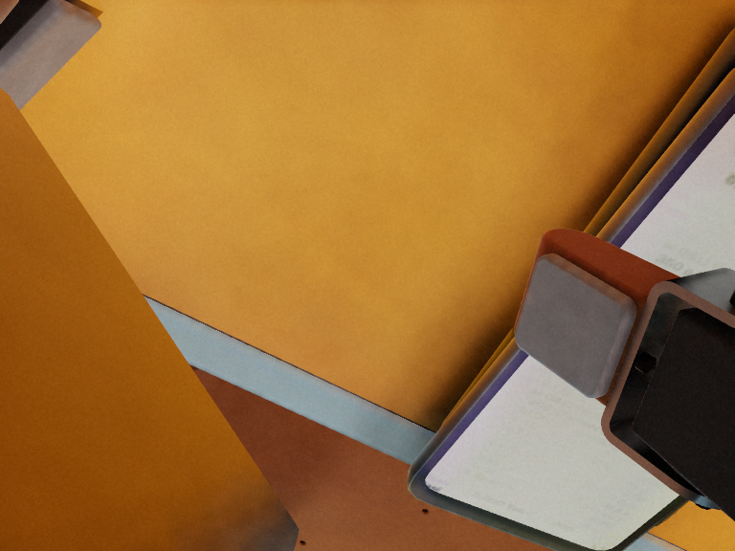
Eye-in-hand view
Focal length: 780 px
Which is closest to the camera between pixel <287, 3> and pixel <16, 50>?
pixel <16, 50>
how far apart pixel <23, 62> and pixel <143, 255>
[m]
0.114 m
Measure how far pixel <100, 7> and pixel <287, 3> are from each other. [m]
0.053 m
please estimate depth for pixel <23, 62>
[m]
0.126 m
